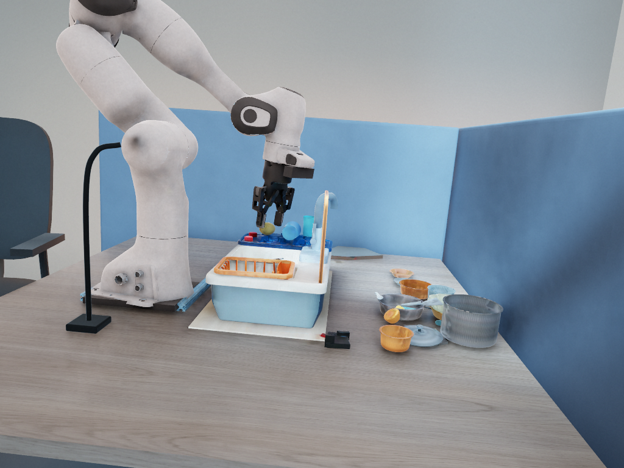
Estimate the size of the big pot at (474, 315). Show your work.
Actual size ≈ 11.2 cm
Opposite edges: (441, 315), (498, 326)
Apparent size = sqrt((498 - 441)^2 + (326 - 315)^2) = 58 px
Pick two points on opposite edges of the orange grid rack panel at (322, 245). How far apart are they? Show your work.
Actual size ≈ 18.4 cm
Opposite edges: (319, 283), (327, 190)
Apparent size = sqrt((327 - 319)^2 + (283 - 190)^2) = 93 px
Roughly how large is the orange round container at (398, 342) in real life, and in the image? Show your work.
Actual size ≈ 5.7 cm
Opposite edges: (381, 338), (411, 338)
Apparent size = 411 - 381 = 30 px
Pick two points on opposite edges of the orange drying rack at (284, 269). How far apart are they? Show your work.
Actual size ≈ 15.8 cm
Opposite edges: (217, 264), (294, 270)
Apparent size = sqrt((294 - 217)^2 + (270 - 264)^2) = 77 px
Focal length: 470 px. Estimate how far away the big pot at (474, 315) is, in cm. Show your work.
Distance from the camera = focal length * actual size / apparent size = 470 * 11.2 / 58 = 90.8 cm
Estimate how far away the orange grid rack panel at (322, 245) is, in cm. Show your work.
Distance from the camera = focal length * actual size / apparent size = 470 * 18.4 / 93 = 93.0 cm
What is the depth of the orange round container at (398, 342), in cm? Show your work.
Distance from the camera = focal length * actual size / apparent size = 470 * 5.7 / 30 = 89.3 cm
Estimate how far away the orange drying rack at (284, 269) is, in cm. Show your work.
Distance from the camera = focal length * actual size / apparent size = 470 * 15.8 / 77 = 96.4 cm
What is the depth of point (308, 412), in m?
0.675
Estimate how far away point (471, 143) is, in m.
1.438
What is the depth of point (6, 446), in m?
0.583
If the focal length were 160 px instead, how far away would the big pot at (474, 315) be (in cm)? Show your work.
Distance from the camera = focal length * actual size / apparent size = 160 * 11.2 / 58 = 30.9 cm
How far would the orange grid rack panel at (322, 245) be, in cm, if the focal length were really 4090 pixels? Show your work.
Distance from the camera = focal length * actual size / apparent size = 4090 * 18.4 / 93 = 809.2 cm
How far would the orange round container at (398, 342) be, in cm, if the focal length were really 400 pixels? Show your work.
Distance from the camera = focal length * actual size / apparent size = 400 * 5.7 / 30 = 76.0 cm
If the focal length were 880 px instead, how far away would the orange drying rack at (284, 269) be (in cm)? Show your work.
Distance from the camera = focal length * actual size / apparent size = 880 * 15.8 / 77 = 180.6 cm
